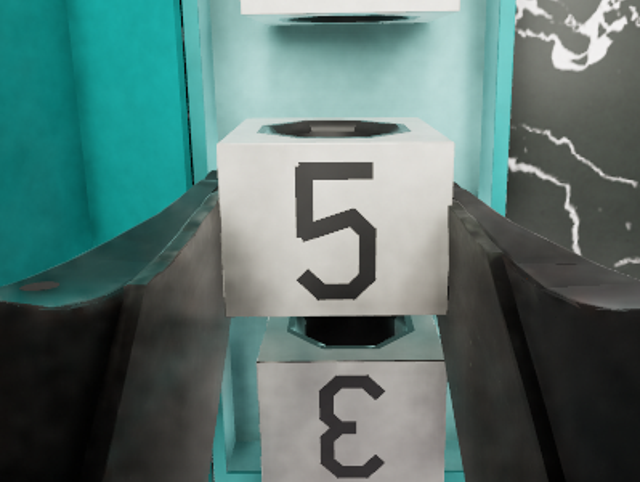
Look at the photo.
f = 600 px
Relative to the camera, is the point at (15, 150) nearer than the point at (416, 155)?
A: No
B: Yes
A

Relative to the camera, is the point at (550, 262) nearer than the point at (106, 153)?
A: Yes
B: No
A

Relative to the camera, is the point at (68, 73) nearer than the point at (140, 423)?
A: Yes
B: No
B

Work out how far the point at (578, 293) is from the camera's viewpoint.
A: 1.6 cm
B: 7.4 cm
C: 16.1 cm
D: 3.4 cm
B

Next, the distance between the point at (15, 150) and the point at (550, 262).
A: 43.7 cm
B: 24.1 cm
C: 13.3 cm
C

